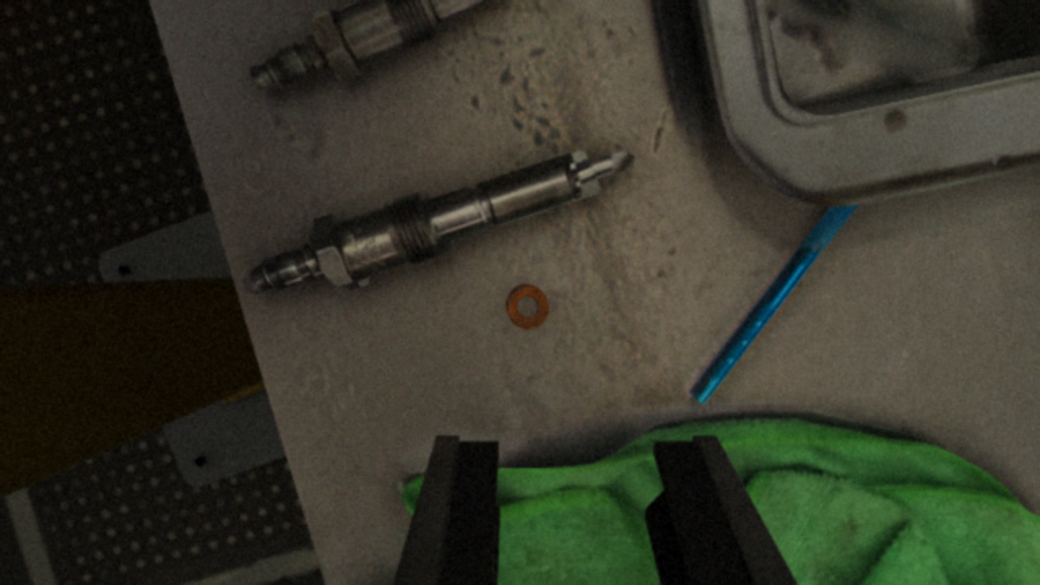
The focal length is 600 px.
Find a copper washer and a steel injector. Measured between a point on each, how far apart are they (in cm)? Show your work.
Copper washer: at (519, 317), depth: about 21.4 cm
Steel injector: at (382, 229), depth: about 19.7 cm
Gap in the image plane: about 5.3 cm
Depth gap = 21.4 - 19.7 = 1.7 cm
Total distance = sqrt(gap in the image plane^2 + depth gap^2) = sqrt(5.3^2 + 1.7^2) = 5.6 cm
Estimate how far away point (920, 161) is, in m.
0.174
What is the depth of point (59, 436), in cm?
48.2
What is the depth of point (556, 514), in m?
0.208
